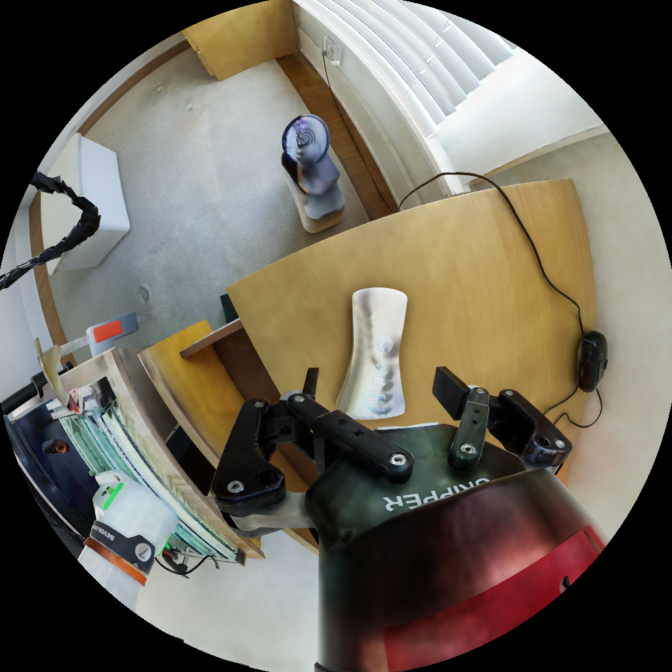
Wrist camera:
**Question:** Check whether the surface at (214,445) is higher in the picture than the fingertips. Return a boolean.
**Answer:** False.

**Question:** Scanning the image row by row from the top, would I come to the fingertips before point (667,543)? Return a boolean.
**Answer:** True.

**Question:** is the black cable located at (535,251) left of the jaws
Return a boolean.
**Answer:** false

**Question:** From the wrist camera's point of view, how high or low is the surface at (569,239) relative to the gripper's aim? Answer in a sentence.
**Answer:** Nudge it 145 mm up.

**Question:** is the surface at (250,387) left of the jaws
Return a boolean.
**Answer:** true

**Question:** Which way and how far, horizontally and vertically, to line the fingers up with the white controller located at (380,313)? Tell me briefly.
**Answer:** Roughly 6 mm to the right and 40 mm up.

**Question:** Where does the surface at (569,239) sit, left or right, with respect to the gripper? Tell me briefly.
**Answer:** From what I can see, right.

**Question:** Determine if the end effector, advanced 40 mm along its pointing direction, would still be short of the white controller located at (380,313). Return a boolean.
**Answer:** false

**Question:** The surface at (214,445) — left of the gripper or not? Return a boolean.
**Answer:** true

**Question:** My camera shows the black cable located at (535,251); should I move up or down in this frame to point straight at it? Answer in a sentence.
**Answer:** Move up in the image.

